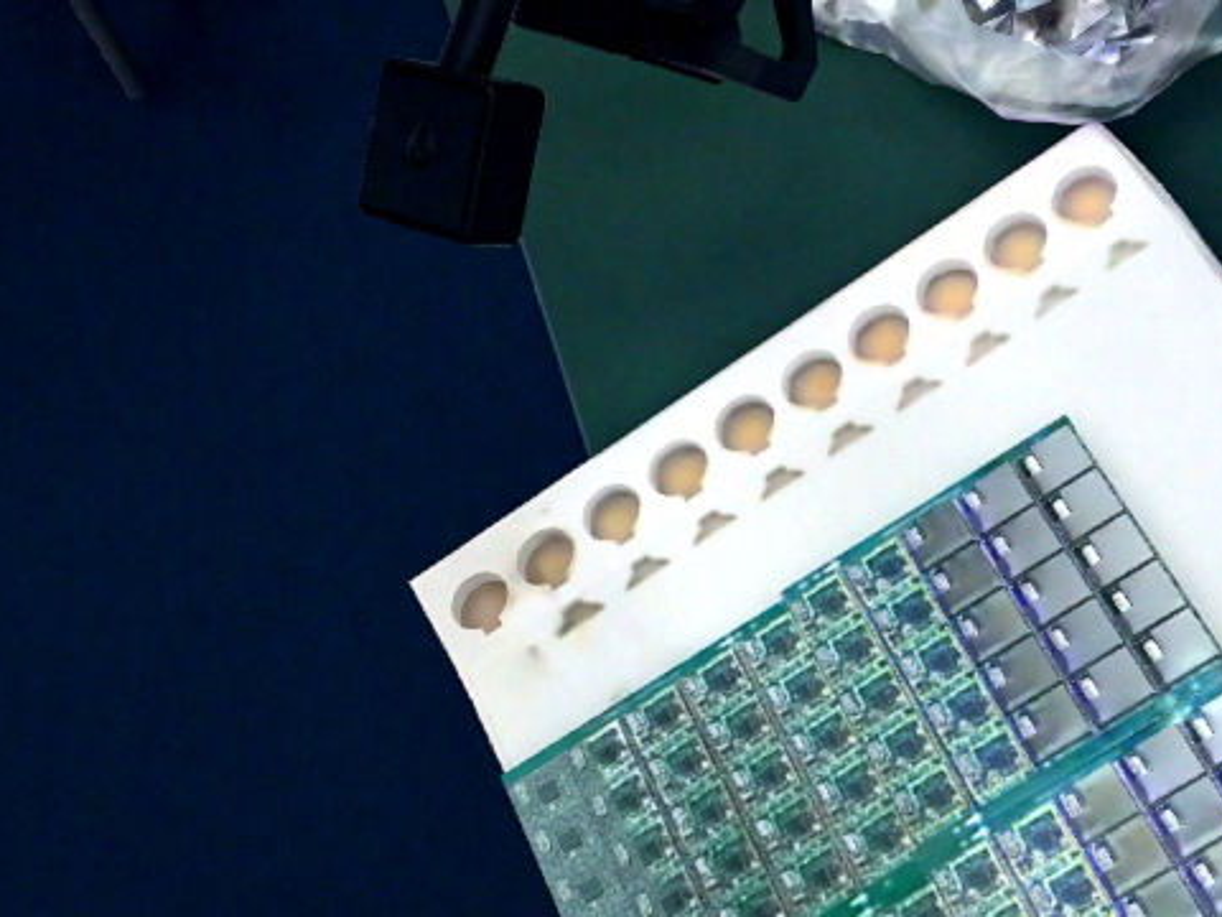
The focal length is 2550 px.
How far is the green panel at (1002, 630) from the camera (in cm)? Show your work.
True span ≈ 10.9 cm
Opposite edges: (845, 725), (1151, 542)
Span in pixels = sqrt((1151 - 845)^2 + (725 - 542)^2) = 357 px
Depth = focal length * true span / span in pixels = 2550 * 10.9 / 357 = 77.9 cm
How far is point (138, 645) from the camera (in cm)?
196.1
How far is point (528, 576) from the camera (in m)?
0.886
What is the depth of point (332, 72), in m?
2.181
